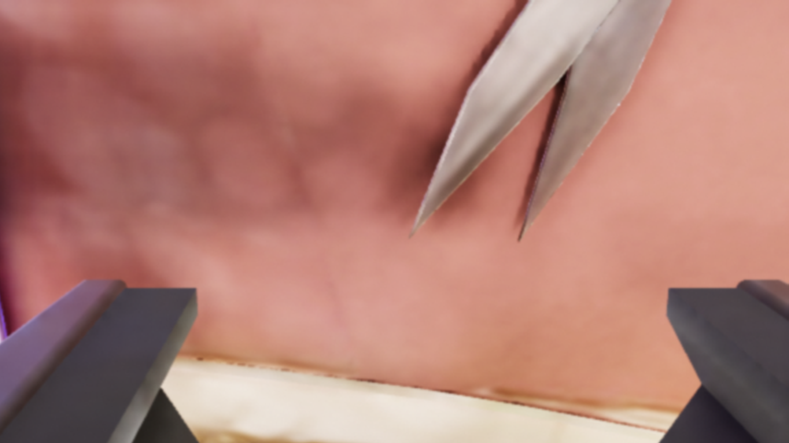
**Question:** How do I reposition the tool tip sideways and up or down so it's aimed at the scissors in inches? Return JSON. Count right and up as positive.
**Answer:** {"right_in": 1.2, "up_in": 1.2}

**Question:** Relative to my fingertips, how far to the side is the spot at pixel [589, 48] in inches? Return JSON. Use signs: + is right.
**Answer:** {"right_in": 1.6}

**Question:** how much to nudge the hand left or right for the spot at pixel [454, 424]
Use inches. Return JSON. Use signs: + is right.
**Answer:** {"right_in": 0.8}

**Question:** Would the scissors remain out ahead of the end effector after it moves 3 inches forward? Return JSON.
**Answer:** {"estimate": true}

